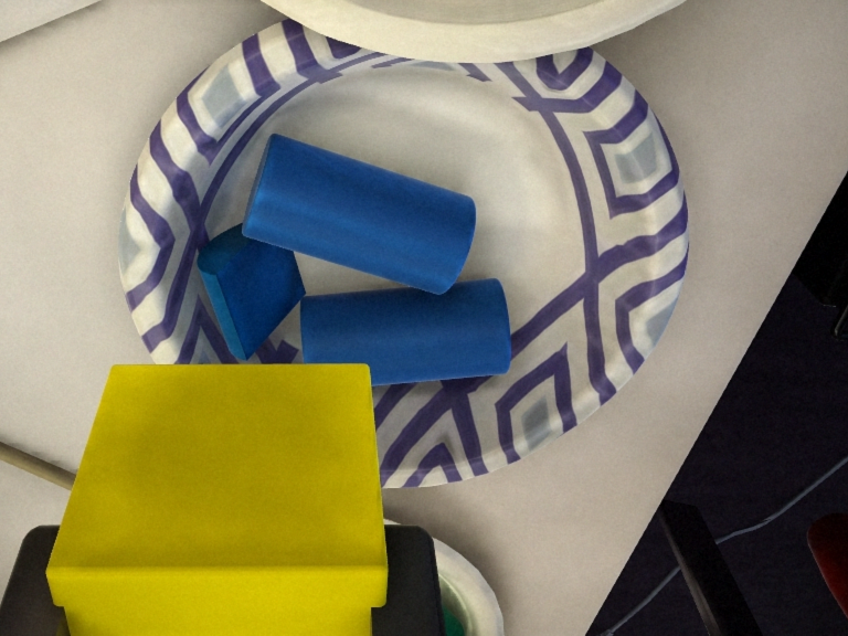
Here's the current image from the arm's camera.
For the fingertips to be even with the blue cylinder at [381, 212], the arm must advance 145 millimeters.
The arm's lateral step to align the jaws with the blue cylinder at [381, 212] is 26 millimeters right.
